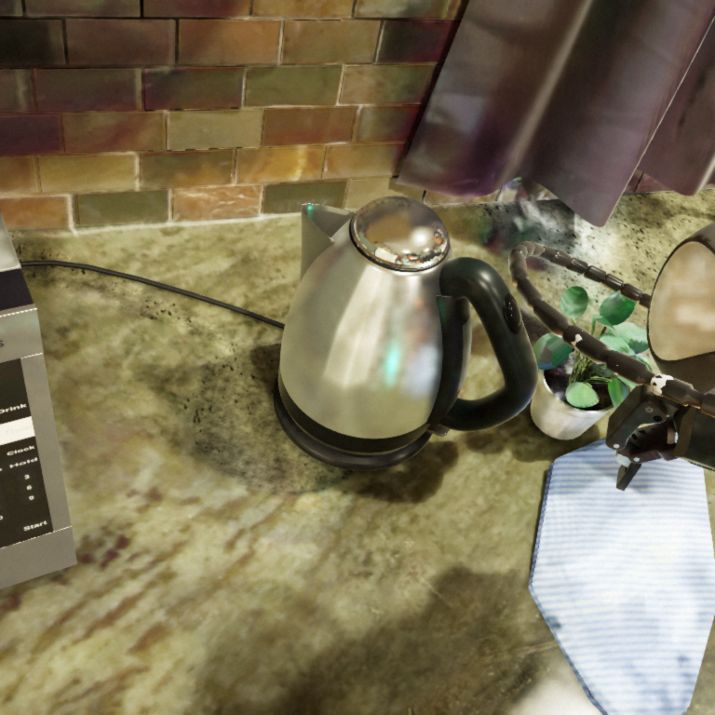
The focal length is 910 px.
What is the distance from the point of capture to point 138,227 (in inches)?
39.09

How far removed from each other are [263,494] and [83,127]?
401 mm

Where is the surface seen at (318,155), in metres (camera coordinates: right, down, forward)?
(-0.042, -0.221, 0.994)

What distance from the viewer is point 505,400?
0.760 meters

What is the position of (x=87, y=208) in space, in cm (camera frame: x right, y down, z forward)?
(-28.6, -15.8, 96.4)

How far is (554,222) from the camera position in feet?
3.675

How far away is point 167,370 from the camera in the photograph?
2.862ft

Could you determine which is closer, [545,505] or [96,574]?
[96,574]

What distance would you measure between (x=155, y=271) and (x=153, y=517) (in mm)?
295

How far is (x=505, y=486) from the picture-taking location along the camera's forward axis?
2.787 feet

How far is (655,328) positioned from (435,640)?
37.6 cm

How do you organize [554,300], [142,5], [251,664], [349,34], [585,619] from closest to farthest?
1. [251,664]
2. [585,619]
3. [142,5]
4. [349,34]
5. [554,300]

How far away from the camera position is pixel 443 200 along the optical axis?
1.101 metres

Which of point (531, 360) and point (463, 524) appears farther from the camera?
point (463, 524)

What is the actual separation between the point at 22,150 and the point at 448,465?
51.2 centimetres

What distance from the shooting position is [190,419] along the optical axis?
84.0 centimetres

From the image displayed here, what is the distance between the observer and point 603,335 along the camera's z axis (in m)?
0.816

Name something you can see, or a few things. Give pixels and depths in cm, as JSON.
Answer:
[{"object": "kettle stand cord", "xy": [220, 303], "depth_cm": 93.3}, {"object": "silver kettle", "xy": [348, 331], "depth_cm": 72.4}]
